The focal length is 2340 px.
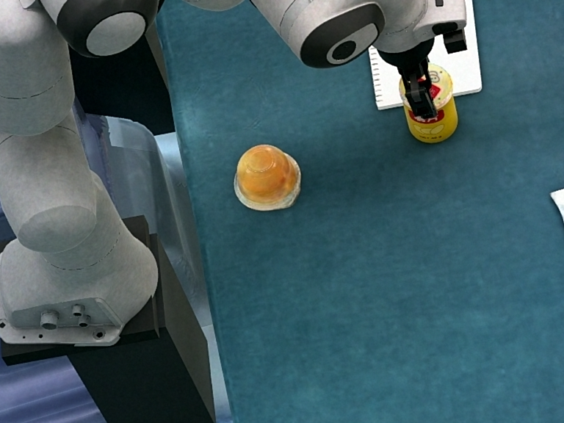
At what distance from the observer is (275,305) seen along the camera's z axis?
300.7 centimetres

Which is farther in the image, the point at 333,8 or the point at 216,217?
the point at 216,217

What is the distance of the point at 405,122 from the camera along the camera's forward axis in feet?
10.185

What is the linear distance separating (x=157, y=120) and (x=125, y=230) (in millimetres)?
597

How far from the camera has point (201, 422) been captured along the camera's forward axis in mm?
3288

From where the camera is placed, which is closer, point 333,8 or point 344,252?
point 333,8

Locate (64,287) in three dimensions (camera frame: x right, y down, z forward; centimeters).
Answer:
(-27.3, 9.5, 293.6)

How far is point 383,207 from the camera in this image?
3048 millimetres

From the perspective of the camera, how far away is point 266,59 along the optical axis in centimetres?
319.1

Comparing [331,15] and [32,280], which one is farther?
[32,280]

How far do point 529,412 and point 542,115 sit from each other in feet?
1.393

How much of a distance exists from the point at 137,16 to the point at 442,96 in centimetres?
66.4

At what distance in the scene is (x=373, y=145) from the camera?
10.157ft

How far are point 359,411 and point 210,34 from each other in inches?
24.23

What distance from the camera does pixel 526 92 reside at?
3093mm

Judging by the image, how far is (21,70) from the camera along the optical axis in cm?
252.7

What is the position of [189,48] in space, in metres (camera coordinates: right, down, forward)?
(-0.128, -0.224, 3.221)

